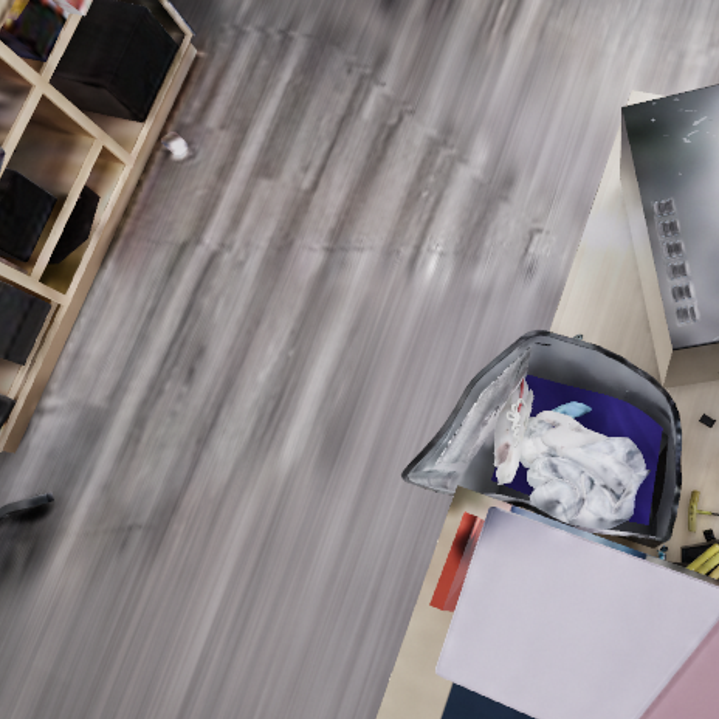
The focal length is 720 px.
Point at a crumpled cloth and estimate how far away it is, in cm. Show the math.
Pixel: (574, 491)
Edges: (522, 463), (637, 489)
Size in the image = √((637 − 522)² + (489 − 463)²) = 118 px
True size ≈ 19.5 cm
Depth = focal length × true size ÷ size in the image = 720 × 19.5 ÷ 118 = 119.0 cm
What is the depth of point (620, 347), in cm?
149.3
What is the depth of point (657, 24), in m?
2.649
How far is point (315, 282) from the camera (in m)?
2.675
